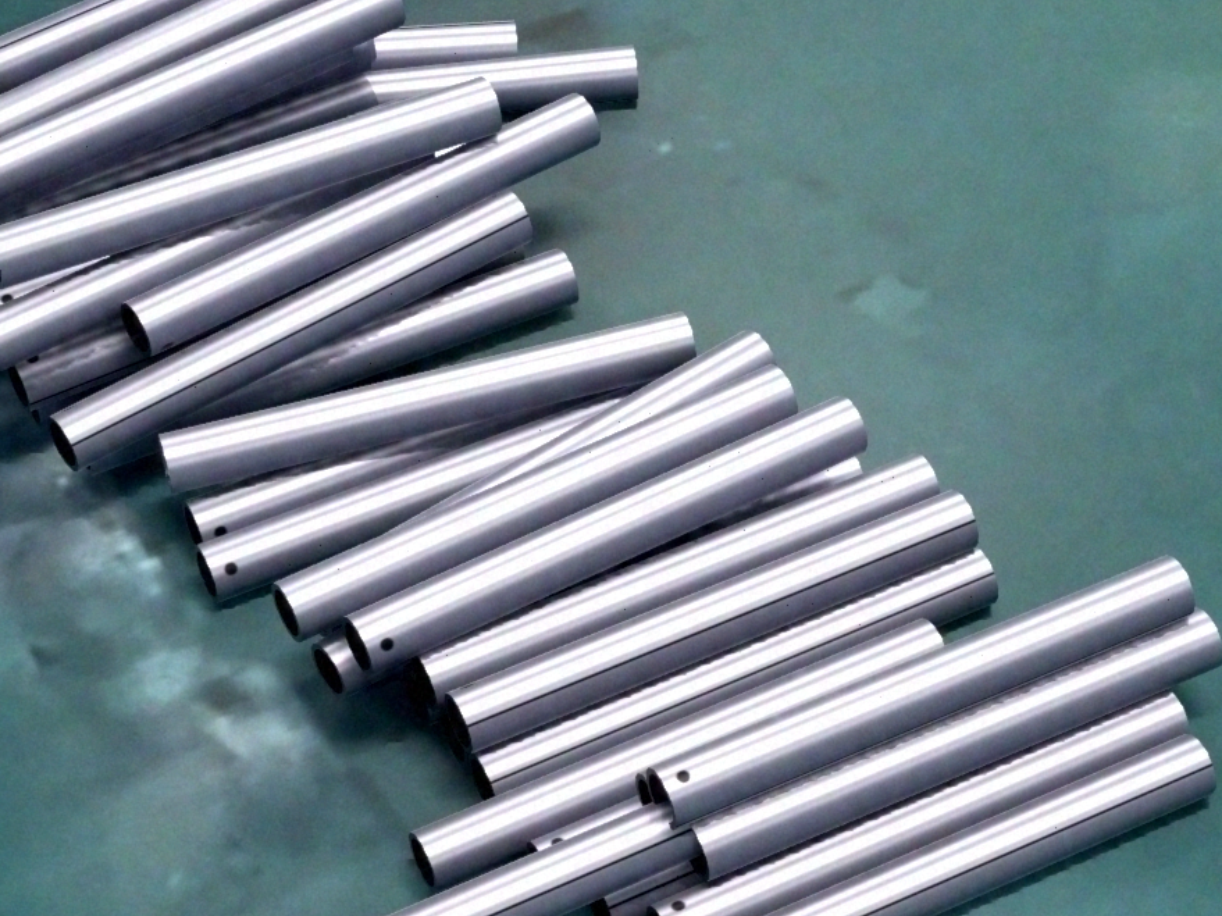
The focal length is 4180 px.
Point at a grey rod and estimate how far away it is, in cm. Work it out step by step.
Position in the image: (100, 225)
Edges: (235, 151), (253, 209)
Span in pixels = √((253 - 235)² + (209 - 151)²) = 61 px
Actual span ≈ 1.6 cm
Depth = focal length × actual span / span in pixels = 4180 × 1.6 / 61 = 109.6 cm
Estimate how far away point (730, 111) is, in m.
1.192
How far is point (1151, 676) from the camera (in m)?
1.000
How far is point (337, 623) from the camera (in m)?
1.005
